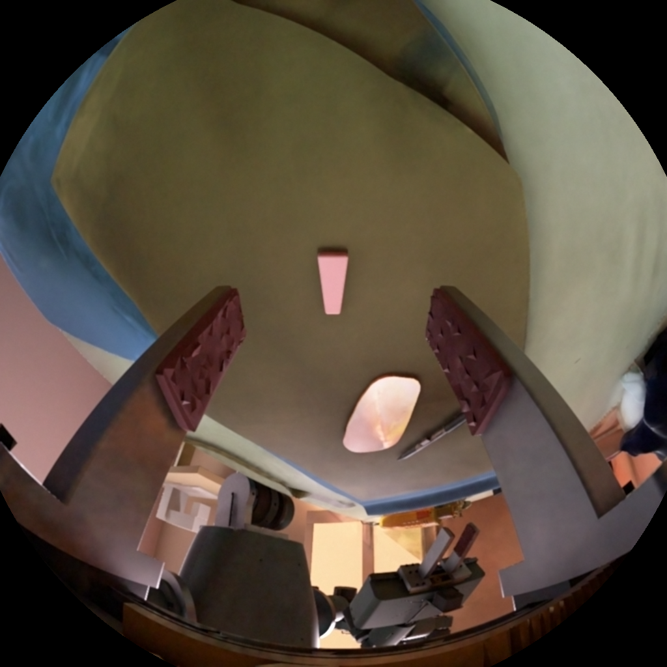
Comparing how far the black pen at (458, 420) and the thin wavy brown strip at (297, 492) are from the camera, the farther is the thin wavy brown strip.
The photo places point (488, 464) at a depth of 33 cm.
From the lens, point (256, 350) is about 16 cm away.
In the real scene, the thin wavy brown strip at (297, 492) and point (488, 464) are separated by 34 cm, point to point.
